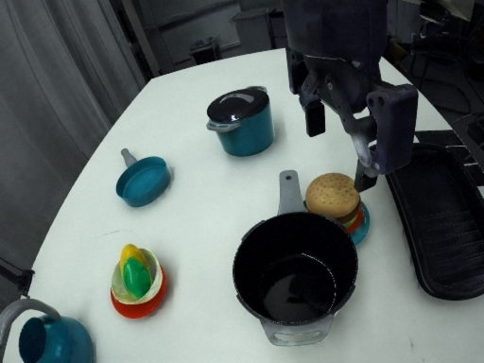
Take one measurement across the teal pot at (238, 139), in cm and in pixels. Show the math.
Actual size ≈ 10.1 cm
Opposite edges: (219, 140), (273, 124)
Size in the image = sqrt((273 - 219)^2 + (140 - 124)^2) = 56 px
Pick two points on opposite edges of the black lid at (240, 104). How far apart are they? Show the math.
Actual size ≈ 11.1 cm
Opposite edges: (207, 113), (268, 97)
Size in the image = sqrt((268 - 207)^2 + (113 - 97)^2) = 63 px
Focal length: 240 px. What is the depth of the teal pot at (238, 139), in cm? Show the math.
Distance from the camera = focal length * actual size / size in the image = 240 * 10.1 / 56 = 43.3 cm
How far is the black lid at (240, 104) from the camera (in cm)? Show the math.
Distance from the camera = focal length * actual size / size in the image = 240 * 11.1 / 63 = 42.3 cm
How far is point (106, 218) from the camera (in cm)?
42.4
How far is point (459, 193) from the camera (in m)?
0.27
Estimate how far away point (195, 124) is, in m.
0.57
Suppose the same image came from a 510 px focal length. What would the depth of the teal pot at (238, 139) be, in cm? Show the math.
Distance from the camera = focal length * actual size / size in the image = 510 * 10.1 / 56 = 92.0 cm
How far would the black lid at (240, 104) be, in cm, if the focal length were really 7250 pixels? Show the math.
Distance from the camera = focal length * actual size / size in the image = 7250 * 11.1 / 63 = 1277.4 cm
